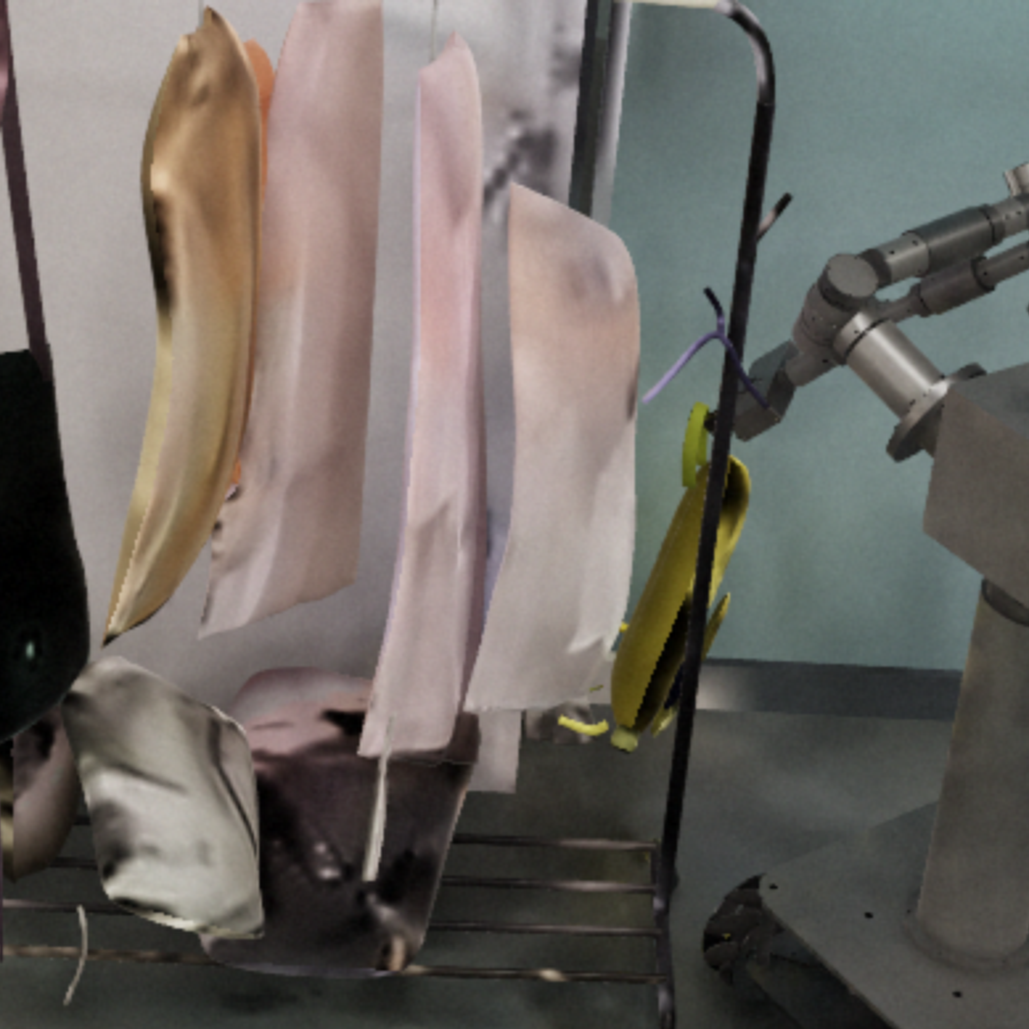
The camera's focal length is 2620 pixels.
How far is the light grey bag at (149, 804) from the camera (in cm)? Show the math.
True size ~ 23.3 cm
Endpoints: (89, 819), (256, 779)
Size in pixels = sqrt((256 - 89)**2 + (819 - 779)**2) = 172 px
Depth = focal length * true size / size in pixels = 2620 * 23.3 / 172 = 354.9 cm
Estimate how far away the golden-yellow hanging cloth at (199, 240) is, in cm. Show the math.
True size ~ 73.0 cm
Endpoints: (170, 597), (218, 13)
Size in pixels = sqrt((218 - 170)**2 + (597 - 13)**2) = 586 px
Depth = focal length * true size / size in pixels = 2620 * 73.0 / 586 = 326.4 cm
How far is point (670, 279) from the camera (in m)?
4.090
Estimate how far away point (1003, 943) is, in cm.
357.5
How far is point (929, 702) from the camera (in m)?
4.545
